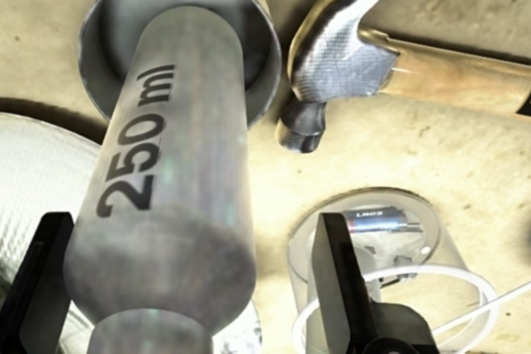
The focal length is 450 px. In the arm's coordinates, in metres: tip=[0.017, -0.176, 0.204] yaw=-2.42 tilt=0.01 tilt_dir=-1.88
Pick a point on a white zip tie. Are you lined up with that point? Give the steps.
White zip tie: pixel (468, 315)
Going straight down, the gripper lands at: (206, 51)
Offset right in the image: about 0.143 m
Offset up in the image: about -0.127 m
Image right, in the arm's axes = (cos(yaw), sin(yaw)) = (cos(-2.42), sin(-2.42)) = (-0.751, -0.661)
Image up, in the arm's axes = (-sin(yaw), cos(yaw)) = (0.661, -0.751)
Move = offset right * image right + offset up * image up = 0.143 * (-0.751, -0.661) + (-0.127) * (0.661, -0.751) = (-0.191, 0.001) m
Target = tip + move = (0.017, -0.176) + (-0.191, 0.001) = (-0.174, -0.175) m
Length of the move = sqrt((-0.191)^2 + 0.001^2) = 0.191 m
Lined up (within 0.02 m)? 0.191 >= 0.02, so no
